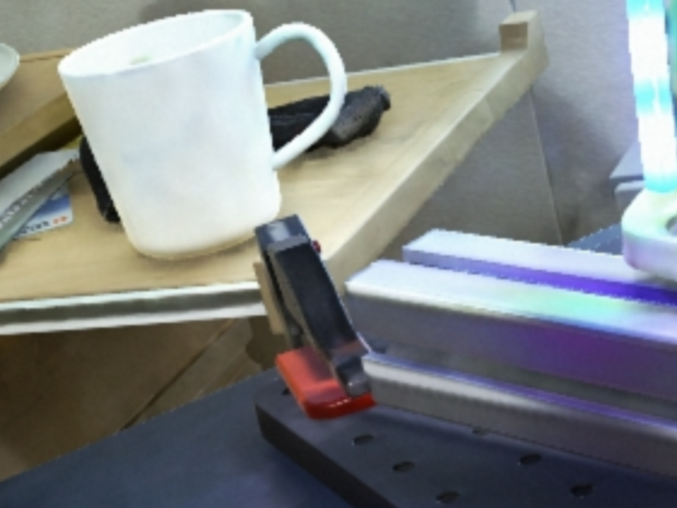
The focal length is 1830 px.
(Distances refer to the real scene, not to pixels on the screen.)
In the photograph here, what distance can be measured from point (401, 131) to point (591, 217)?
1.033 feet

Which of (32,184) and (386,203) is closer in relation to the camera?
(386,203)

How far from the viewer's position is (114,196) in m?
0.890

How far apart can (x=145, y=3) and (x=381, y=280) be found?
86.9cm

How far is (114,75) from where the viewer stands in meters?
0.843

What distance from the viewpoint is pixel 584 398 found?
18.81 inches

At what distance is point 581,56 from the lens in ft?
4.081

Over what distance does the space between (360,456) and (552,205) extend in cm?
80.0

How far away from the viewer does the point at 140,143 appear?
2.813 ft

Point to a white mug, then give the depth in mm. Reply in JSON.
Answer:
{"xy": [203, 138], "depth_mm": 858}

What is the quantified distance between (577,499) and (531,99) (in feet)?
2.722

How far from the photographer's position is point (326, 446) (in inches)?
20.39

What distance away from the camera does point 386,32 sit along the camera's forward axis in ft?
4.211

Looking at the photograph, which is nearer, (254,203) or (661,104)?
(661,104)

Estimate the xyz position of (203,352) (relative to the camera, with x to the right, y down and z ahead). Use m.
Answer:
(-0.091, 0.067, 1.238)

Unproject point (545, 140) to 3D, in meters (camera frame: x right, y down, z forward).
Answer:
(0.145, -0.079, 1.279)

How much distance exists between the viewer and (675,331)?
0.437 meters
